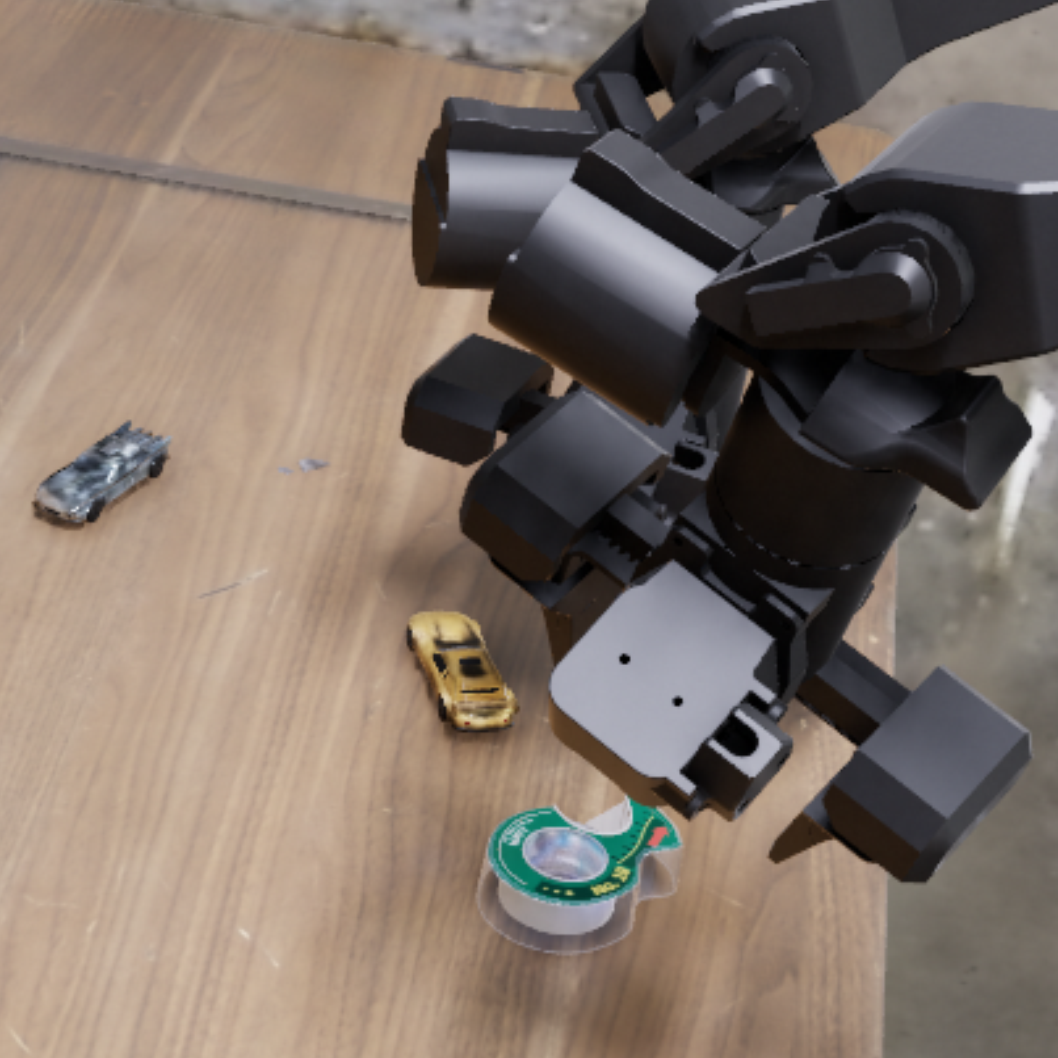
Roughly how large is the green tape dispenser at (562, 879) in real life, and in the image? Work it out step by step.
Actual size ≈ 7.8 cm
Edge pixels: (478, 889), (682, 866)
Size in the image = √((682 - 478)² + (889 - 866)²) = 205 px
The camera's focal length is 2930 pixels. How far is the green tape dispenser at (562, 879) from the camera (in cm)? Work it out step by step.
Distance from the camera = focal length · actual size / size in the image = 2930 · 7.8 / 205 = 111.5 cm
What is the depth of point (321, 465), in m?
1.297
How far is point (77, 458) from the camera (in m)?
1.252
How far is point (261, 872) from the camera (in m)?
1.054
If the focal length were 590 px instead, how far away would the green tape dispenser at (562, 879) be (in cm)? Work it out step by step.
Distance from the camera = focal length · actual size / size in the image = 590 · 7.8 / 205 = 22.4 cm
